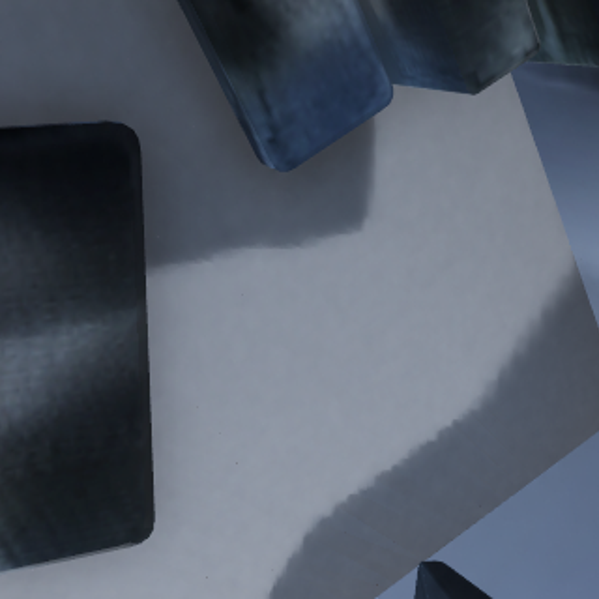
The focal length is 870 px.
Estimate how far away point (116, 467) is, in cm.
18.0
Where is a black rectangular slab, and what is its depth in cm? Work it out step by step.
Location: (62, 463)
Edge pixels: (23, 125), (50, 564)
Size in the image = √((50 − 23)² + (564 − 125)²) = 440 px
True size ≈ 9.0 cm
Depth = focal length × true size ÷ size in the image = 870 × 9.0 ÷ 440 = 17.8 cm
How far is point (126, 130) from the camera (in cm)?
16.2
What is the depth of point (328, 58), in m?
0.17
